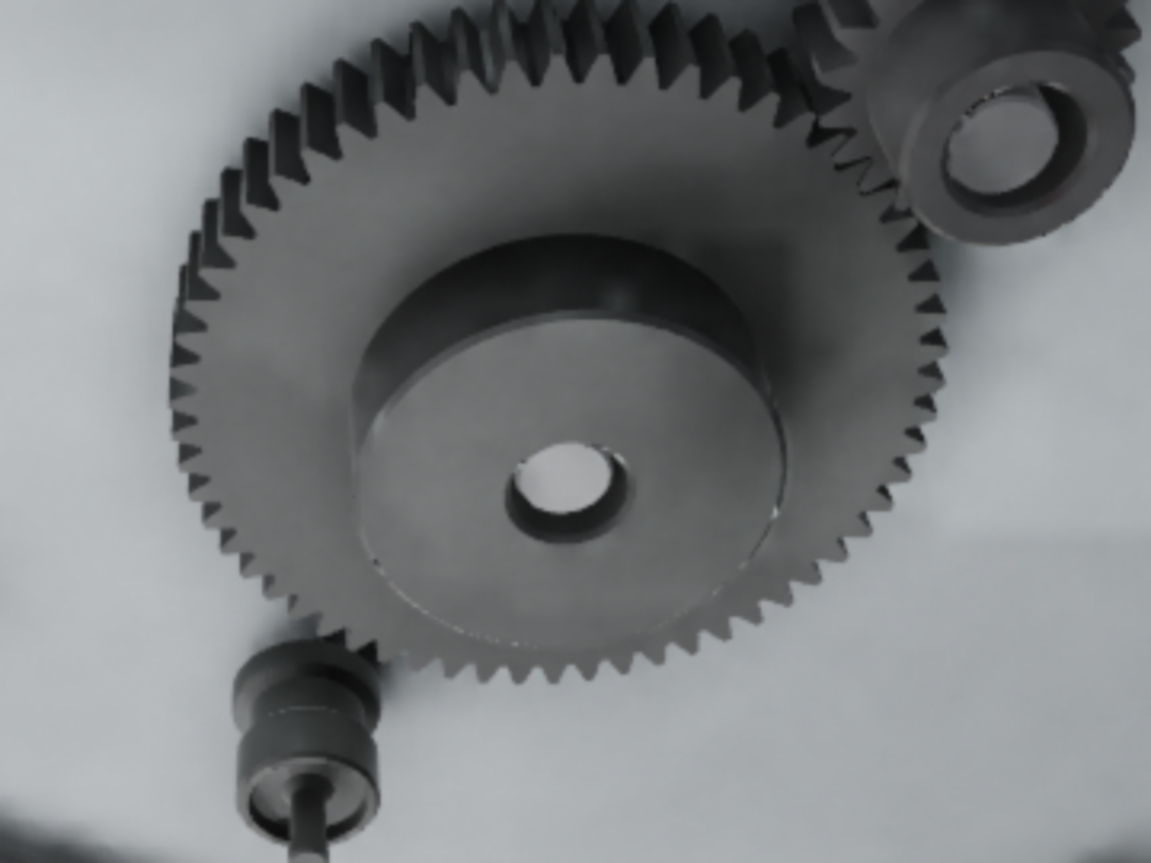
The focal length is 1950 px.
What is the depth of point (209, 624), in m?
0.187
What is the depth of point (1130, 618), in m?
0.189
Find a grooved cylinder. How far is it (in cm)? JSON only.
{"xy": [286, 762], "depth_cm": 17.8}
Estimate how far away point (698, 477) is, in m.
0.149
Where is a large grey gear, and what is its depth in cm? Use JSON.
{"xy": [500, 199], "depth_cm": 14.5}
